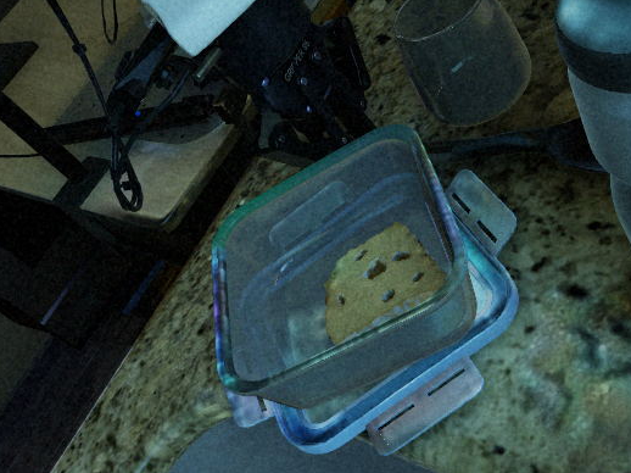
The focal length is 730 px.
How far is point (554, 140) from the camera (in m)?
0.472
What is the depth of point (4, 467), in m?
2.170
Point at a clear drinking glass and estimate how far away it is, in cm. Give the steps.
Location: (446, 55)
Edges: (410, 78), (515, 25)
Size in the image = √((515 − 410)² + (78 − 25)²) = 118 px
Actual size ≈ 7.9 cm
Depth = focal length × actual size ÷ size in the image = 730 × 7.9 ÷ 118 = 48.9 cm
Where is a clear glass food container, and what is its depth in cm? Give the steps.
Location: (268, 316)
Edges: (214, 328), (454, 219)
Size in the image = √((454 − 214)² + (328 − 219)²) = 264 px
Actual size ≈ 16.5 cm
Depth = focal length × actual size ÷ size in the image = 730 × 16.5 ÷ 264 = 45.6 cm
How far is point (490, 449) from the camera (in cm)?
39.0
